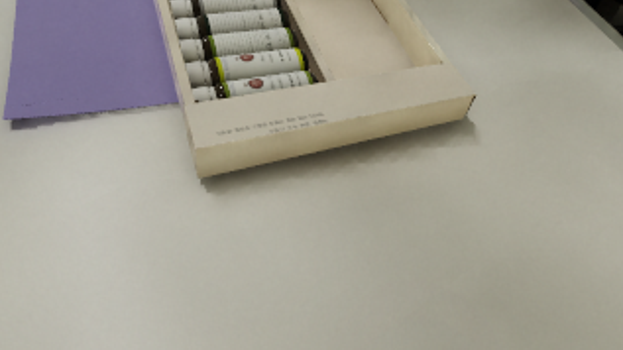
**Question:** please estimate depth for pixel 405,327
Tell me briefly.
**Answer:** Looks like 10.0 inches.

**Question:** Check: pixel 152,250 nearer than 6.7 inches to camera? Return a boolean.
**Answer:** false

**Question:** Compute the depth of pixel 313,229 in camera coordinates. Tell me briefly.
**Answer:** Around 11.2 inches.

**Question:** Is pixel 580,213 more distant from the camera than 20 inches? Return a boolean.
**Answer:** false

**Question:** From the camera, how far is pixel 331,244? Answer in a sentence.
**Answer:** It's about 11.0 inches away.

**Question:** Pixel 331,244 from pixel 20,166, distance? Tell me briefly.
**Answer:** Best guess: 7.0 inches.

